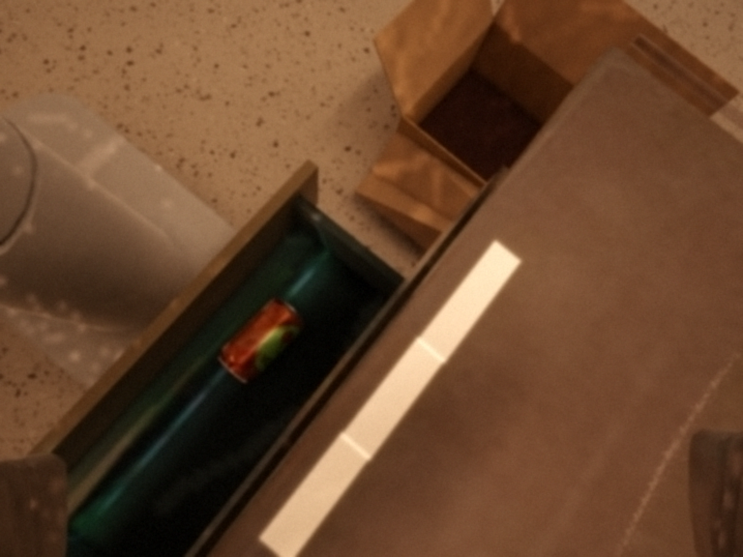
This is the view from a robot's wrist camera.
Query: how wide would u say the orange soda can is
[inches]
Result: 2.5 inches
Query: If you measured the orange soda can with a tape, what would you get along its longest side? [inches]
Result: 4.8 inches
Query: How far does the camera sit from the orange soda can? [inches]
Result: 23.6 inches
